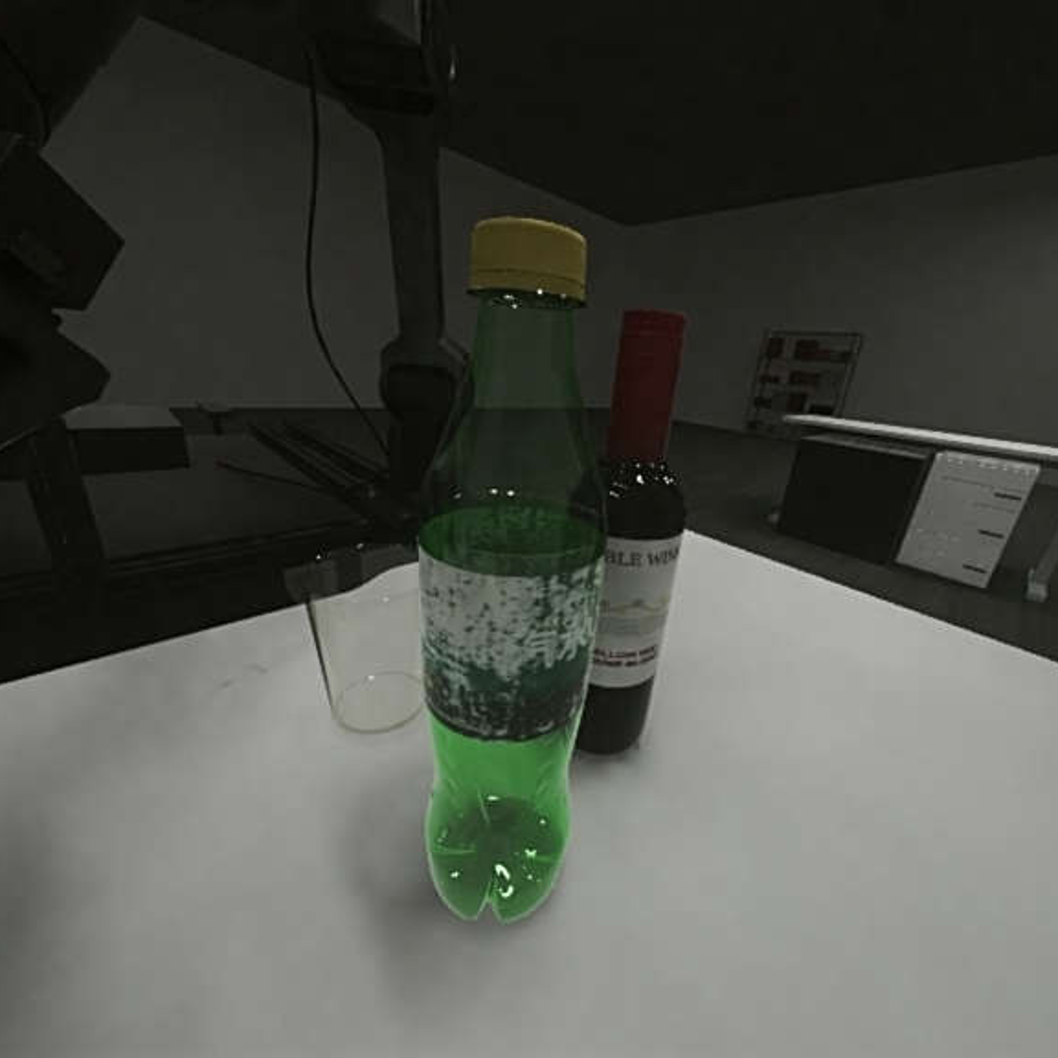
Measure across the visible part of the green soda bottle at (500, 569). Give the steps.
Actual span ≈ 5.6 cm
Endpoints: (418, 569), (602, 569)
Span in the image = 602 - 418 = 184 px
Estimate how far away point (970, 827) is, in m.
0.238
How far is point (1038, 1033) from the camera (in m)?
0.162
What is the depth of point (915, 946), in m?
0.184
